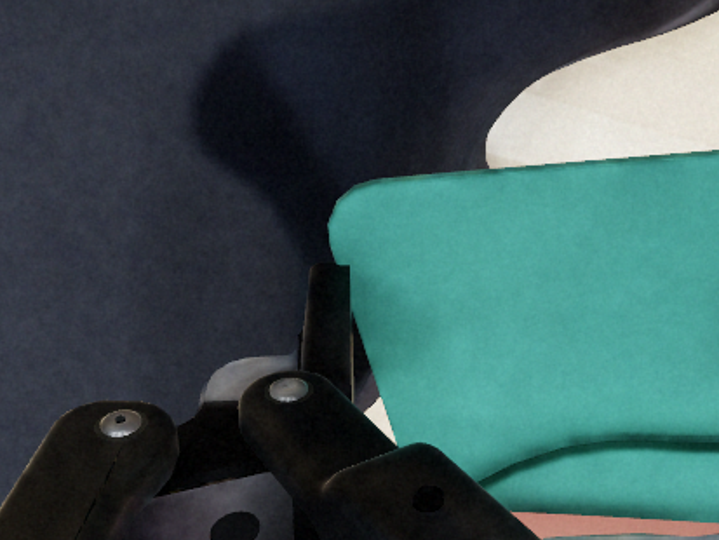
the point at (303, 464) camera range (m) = 0.104
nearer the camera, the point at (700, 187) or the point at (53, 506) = point at (53, 506)
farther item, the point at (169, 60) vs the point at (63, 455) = point at (169, 60)
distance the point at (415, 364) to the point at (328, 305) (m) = 0.025
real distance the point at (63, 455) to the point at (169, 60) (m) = 0.114
